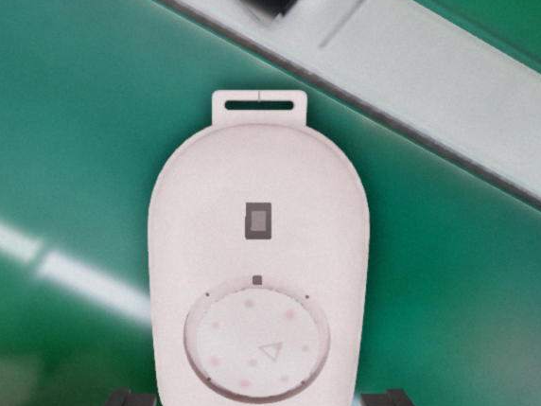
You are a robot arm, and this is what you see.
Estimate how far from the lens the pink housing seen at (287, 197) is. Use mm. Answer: The pink housing seen at (287, 197) sits about 125 millimeters away.
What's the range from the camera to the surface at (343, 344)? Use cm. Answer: The camera is 14.1 centimeters from the surface at (343, 344).
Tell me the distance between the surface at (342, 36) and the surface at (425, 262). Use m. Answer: Looks like 0.110 meters.
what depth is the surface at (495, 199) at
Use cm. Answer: Close to 15.8 centimeters.
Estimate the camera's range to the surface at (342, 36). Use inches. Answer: I'd say 5.2 inches.
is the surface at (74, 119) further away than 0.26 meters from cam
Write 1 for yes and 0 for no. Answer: 0
